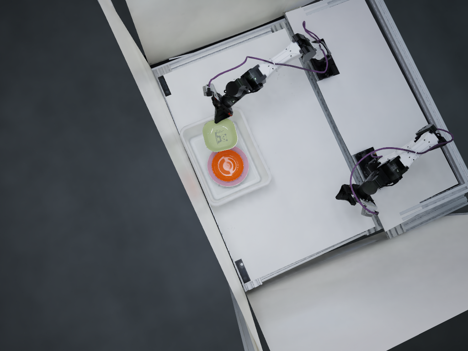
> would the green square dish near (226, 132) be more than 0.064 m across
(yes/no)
yes
